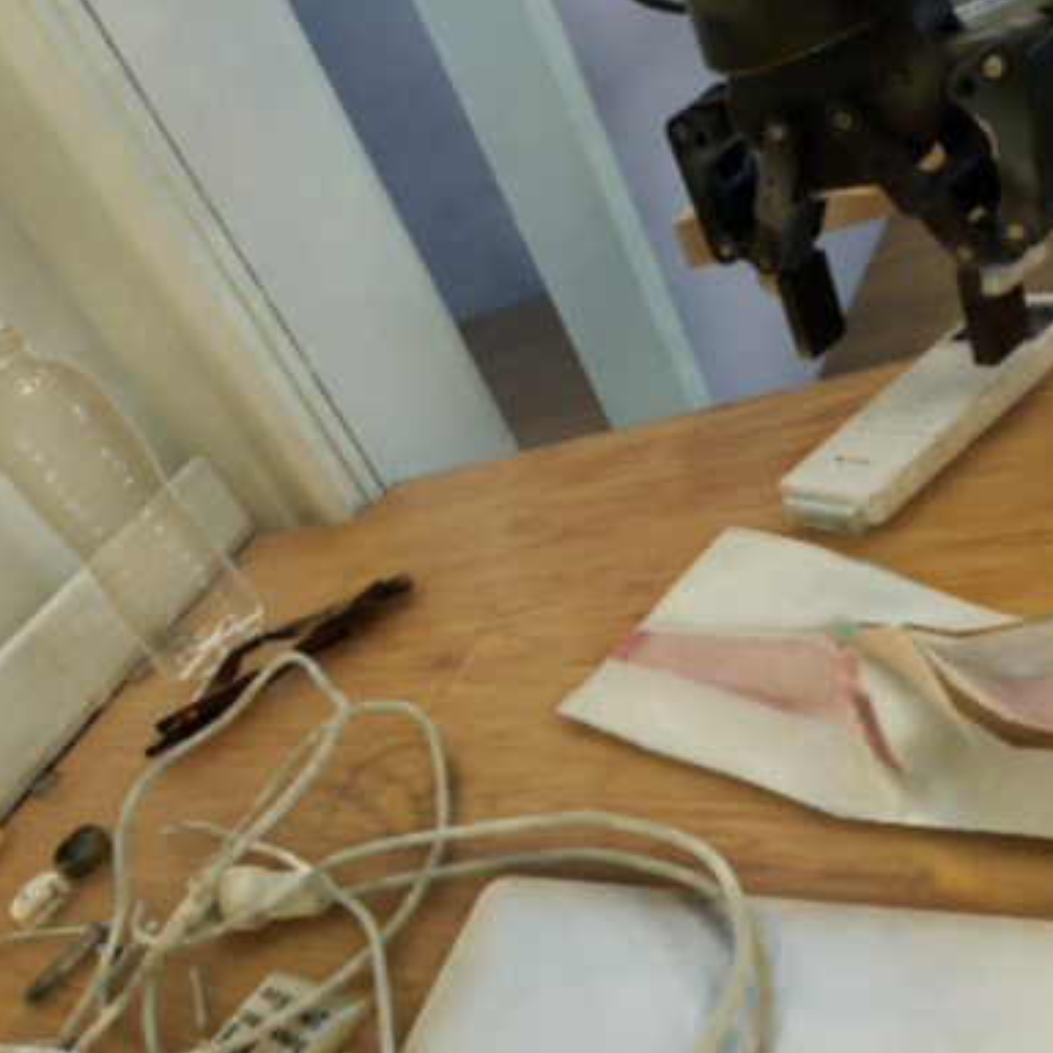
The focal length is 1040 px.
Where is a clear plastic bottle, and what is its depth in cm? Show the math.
Location: (165, 607)
Edges: (66, 547), (161, 469)
Apparent size = sqrt((161 - 66)^2 + (547 - 469)^2) = 123 px
Physical size ≈ 6.0 cm
Depth = focal length * physical size / apparent size = 1040 * 6.0 / 123 = 50.7 cm
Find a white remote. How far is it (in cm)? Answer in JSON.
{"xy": [898, 445], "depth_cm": 37.4}
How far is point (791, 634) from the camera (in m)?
0.33
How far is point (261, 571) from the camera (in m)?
0.64
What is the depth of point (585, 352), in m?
1.61
